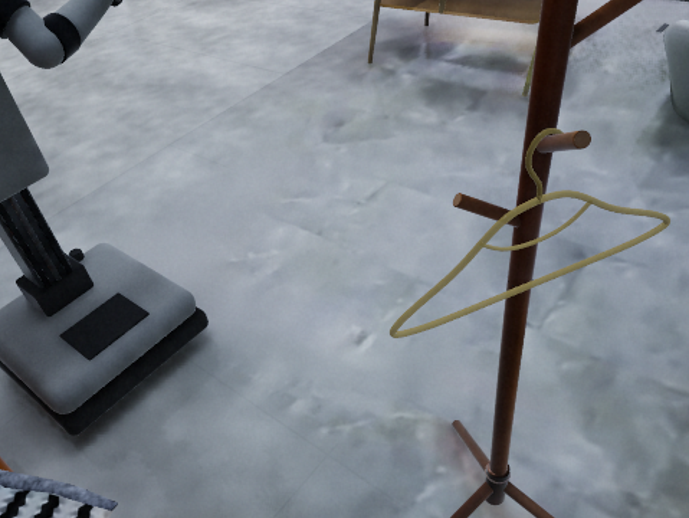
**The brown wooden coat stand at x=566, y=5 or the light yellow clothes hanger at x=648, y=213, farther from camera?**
light yellow clothes hanger

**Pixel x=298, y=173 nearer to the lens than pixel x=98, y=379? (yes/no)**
No

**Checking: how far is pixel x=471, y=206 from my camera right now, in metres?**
0.70

